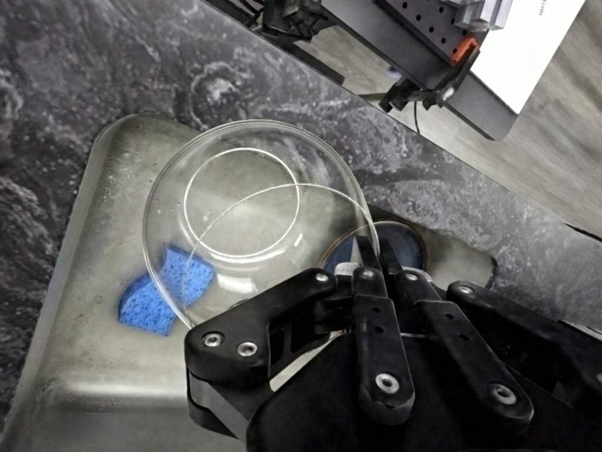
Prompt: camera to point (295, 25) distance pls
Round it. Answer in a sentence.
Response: From the lens, point (295, 25) is about 0.51m away.

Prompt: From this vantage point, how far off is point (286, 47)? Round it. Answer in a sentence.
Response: Judging by eye, point (286, 47) is 1.00m from the camera.

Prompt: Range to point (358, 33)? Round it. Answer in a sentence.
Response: Looking through the camera, point (358, 33) is about 0.41m away.

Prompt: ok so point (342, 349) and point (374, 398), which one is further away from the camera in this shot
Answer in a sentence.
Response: Given point (342, 349) and point (374, 398), the farther one from the lens is point (342, 349).

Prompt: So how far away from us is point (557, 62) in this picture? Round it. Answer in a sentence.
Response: From where the picture was taken, point (557, 62) is about 1.57m away.

